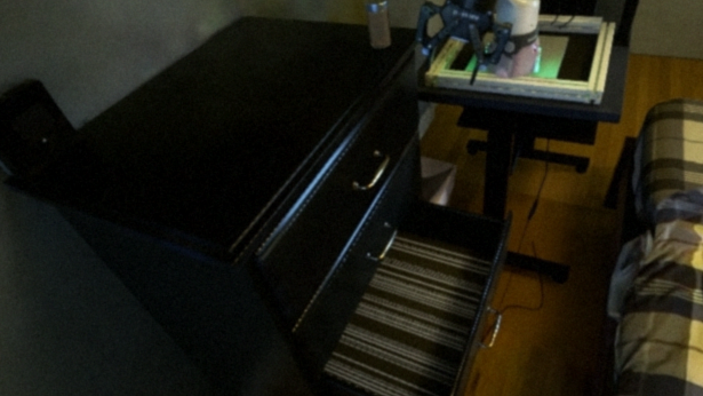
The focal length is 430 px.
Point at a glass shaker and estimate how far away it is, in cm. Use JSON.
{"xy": [380, 41], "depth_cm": 87.9}
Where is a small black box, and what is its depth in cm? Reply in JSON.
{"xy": [44, 134], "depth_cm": 71.7}
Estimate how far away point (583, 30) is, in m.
1.454
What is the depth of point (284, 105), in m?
0.779
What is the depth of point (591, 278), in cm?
178.7
